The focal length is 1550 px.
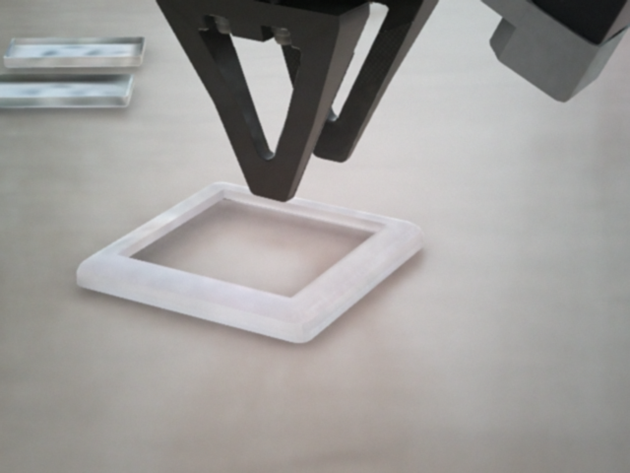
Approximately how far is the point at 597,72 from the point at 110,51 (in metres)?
0.313

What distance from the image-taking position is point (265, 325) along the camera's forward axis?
0.465 meters

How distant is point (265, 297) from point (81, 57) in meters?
0.275

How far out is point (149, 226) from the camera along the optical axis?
0.520m

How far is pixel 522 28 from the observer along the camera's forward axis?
1.505 feet

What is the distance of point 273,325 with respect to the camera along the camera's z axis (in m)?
0.463

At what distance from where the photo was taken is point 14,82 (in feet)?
2.245

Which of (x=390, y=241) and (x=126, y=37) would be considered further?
(x=126, y=37)

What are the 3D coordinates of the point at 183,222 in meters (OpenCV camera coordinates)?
(-0.045, -0.005, 0.531)

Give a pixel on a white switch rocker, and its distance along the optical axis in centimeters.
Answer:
(26, 86), 67.9 centimeters

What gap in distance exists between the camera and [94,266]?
1.621 feet

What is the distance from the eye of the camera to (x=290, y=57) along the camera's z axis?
1.795ft

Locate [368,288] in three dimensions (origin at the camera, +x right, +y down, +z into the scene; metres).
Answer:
(0.017, 0.016, 0.493)

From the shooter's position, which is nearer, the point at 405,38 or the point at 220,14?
the point at 220,14

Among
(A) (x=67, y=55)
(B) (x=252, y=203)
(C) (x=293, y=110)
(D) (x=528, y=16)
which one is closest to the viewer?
(D) (x=528, y=16)

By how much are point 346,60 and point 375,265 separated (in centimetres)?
6.6

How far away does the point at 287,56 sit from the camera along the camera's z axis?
0.548 m
